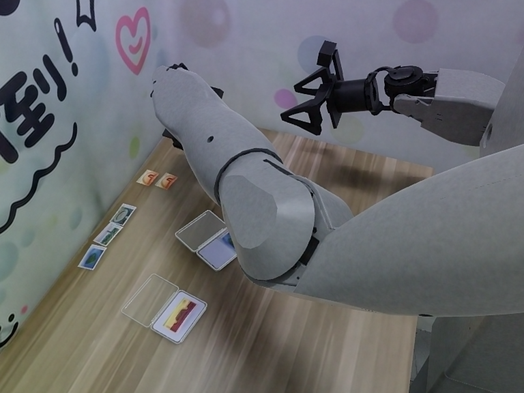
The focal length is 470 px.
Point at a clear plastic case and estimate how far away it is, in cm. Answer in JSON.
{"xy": [146, 313], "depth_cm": 75.8}
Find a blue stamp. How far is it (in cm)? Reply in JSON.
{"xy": [94, 252], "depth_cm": 84.1}
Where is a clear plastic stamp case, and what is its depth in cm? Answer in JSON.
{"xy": [193, 235], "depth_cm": 86.7}
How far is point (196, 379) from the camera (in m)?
0.69
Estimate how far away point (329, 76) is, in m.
0.90
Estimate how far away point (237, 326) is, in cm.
74.7
